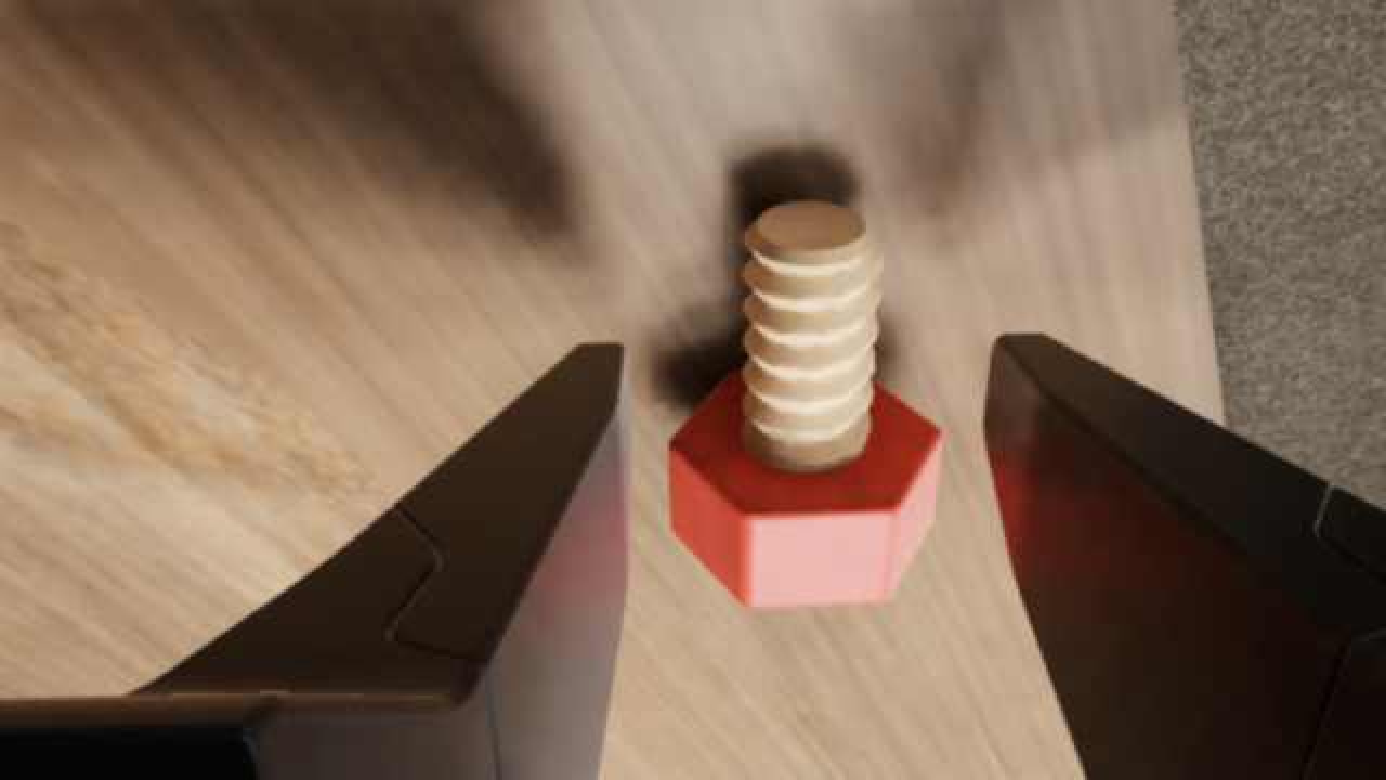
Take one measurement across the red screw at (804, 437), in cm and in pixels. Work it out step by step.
Physical size ≈ 3.8 cm
Opposite edges: (804, 202), (804, 606)
Size in pixels = 606 − 202 = 404 px
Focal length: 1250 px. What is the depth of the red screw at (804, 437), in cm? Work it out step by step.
Distance = focal length × physical size ÷ size in pixels = 1250 × 3.8 ÷ 404 = 11.8 cm
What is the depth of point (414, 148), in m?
0.110
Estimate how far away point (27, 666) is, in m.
0.173
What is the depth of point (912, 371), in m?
0.135
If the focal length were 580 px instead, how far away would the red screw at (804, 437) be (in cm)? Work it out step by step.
Distance = focal length × physical size ÷ size in pixels = 580 × 3.8 ÷ 404 = 5.5 cm
